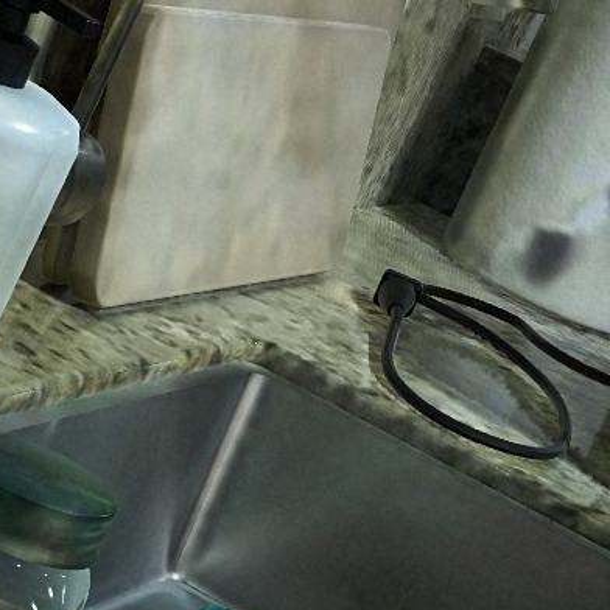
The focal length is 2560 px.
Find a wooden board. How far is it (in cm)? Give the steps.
Pixel: (263, 140)
Endpoints: (203, 292), (259, 14)
Size in the image = √((259 - 203)² + (292 - 14)²) = 284 px
Real size ≈ 14.9 cm
Depth = focal length · real size / size in the image = 2560 · 14.9 / 284 = 134.3 cm
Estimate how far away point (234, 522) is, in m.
1.369
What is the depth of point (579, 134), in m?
1.708
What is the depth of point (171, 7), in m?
1.264
